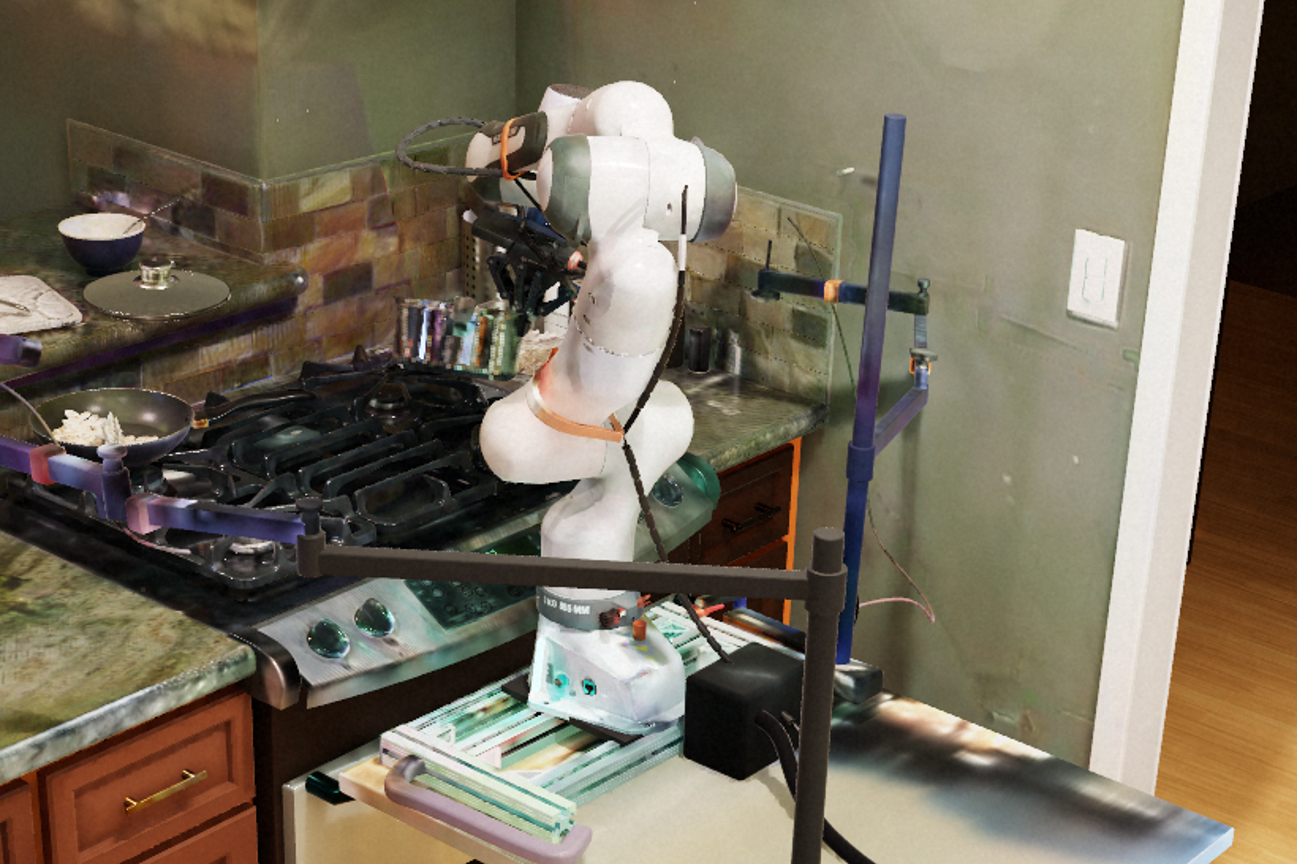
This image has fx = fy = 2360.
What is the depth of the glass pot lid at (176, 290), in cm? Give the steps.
Physical size ≈ 19.3 cm
Edge pixels: (82, 290), (230, 290)
Apparent size = 230 - 82 = 148 px
Distance from the camera = focal length * physical size / apparent size = 2360 * 19.3 / 148 = 307.8 cm
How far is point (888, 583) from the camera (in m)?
3.606
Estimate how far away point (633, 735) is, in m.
2.788
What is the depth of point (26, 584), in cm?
279.1
